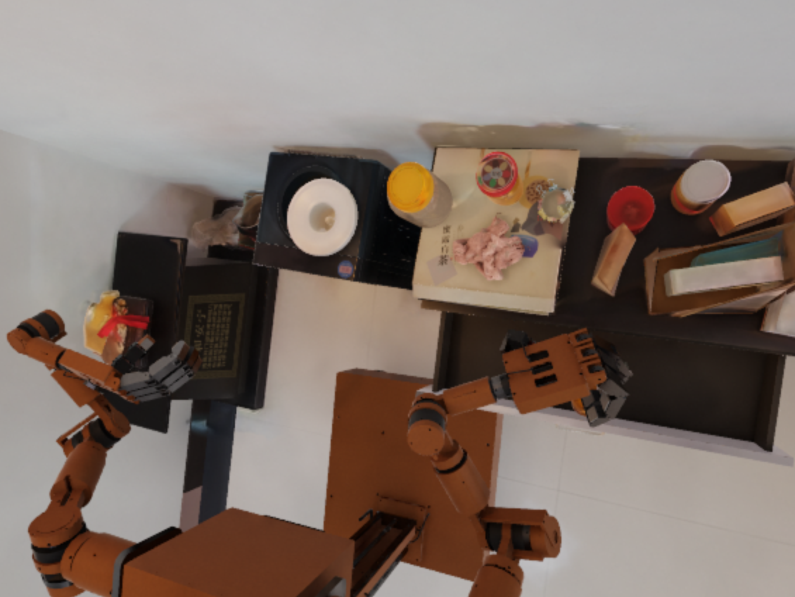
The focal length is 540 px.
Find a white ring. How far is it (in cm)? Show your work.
Pixel: (322, 204)
Endpoints: (322, 179), (322, 255)
Span in the image = 255 - 179 = 76 px
Actual span ≈ 17.6 cm
Distance from the camera = focal length × actual span / span in the image = 540 × 17.6 / 76 = 125.1 cm
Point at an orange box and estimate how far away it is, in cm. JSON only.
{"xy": [729, 216], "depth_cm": 89.6}
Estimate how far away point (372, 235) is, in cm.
125.7
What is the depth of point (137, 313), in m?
1.831
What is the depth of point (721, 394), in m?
1.118
